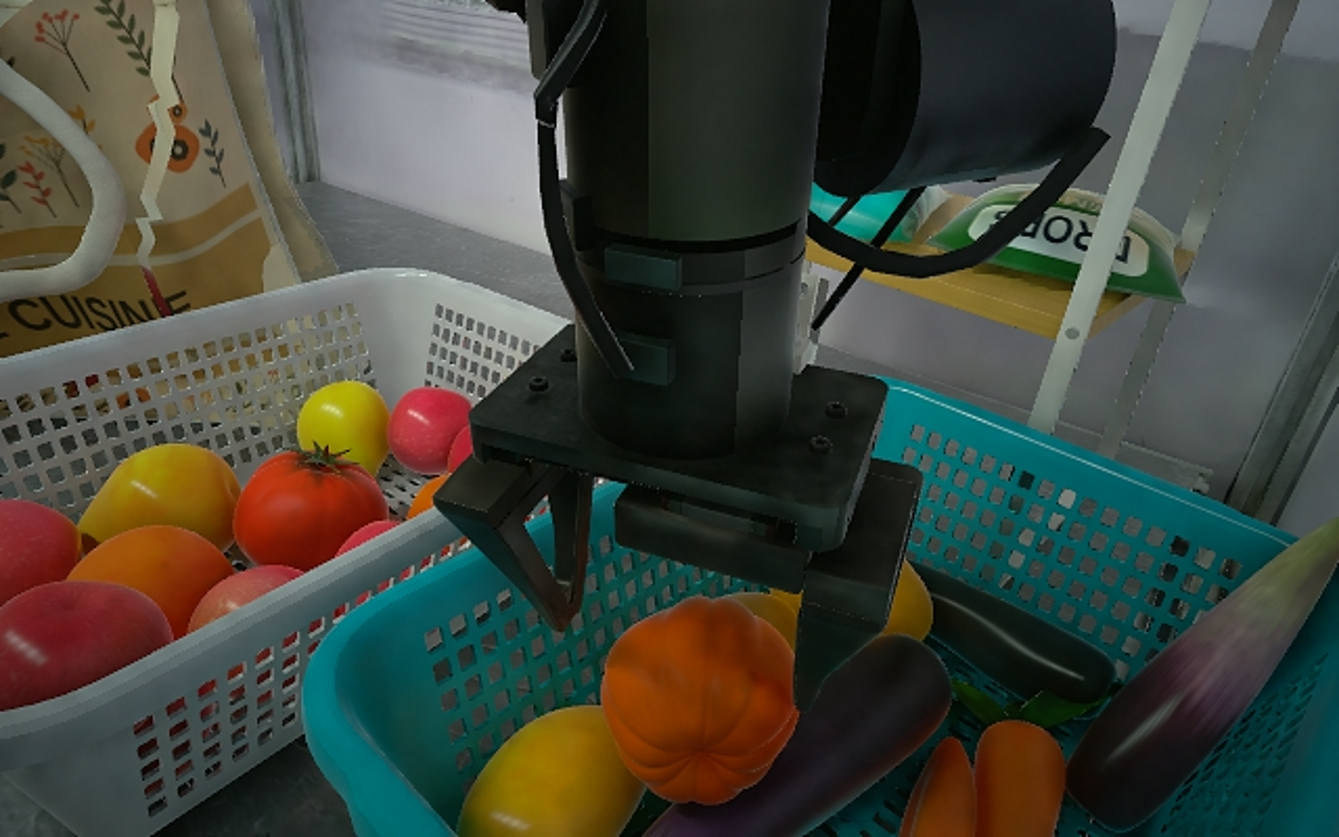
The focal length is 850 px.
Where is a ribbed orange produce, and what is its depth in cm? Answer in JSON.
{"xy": [714, 685], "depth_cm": 27.8}
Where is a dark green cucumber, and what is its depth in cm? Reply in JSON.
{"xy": [1068, 664], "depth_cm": 38.4}
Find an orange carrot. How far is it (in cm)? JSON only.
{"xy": [1011, 785], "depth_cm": 33.3}
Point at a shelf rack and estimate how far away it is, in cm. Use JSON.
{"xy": [1030, 293], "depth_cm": 44.7}
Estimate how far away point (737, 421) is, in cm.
20.5
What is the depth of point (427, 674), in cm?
30.4
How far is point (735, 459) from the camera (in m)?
0.21
